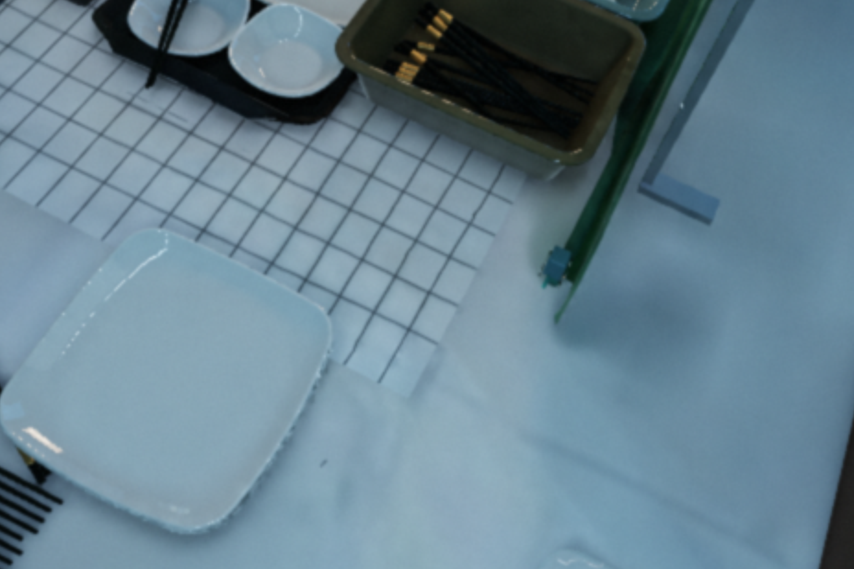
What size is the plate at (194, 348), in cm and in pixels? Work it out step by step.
True span ≈ 24.0 cm
Edge pixels: (95, 494), (235, 261)
Apparent span = √((235 - 95)² + (494 - 261)²) = 272 px
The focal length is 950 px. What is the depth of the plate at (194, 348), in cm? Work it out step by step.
Depth = focal length × true span / apparent span = 950 × 24.0 / 272 = 83.8 cm
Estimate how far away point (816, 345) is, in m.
1.012
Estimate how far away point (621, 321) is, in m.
0.995
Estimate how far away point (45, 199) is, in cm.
97.7
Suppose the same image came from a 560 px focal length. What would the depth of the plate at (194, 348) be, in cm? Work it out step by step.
Depth = focal length × true span / apparent span = 560 × 24.0 / 272 = 49.4 cm
